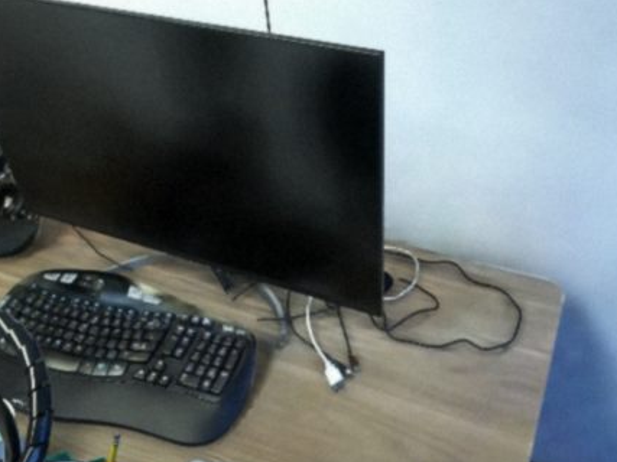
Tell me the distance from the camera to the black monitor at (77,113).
Approx. 38.9 in.
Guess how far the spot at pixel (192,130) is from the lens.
Approx. 35.2 in.
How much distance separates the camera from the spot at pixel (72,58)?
Approx. 36.2 in.
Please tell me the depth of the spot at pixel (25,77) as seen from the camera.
Approx. 39.1 in.
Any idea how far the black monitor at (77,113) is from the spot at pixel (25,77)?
Approx. 3.8 in.
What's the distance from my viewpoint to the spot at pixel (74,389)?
Approx. 38.6 in.
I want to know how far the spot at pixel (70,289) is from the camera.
Approx. 44.0 in.
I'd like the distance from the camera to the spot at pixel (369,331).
Approx. 41.5 in.
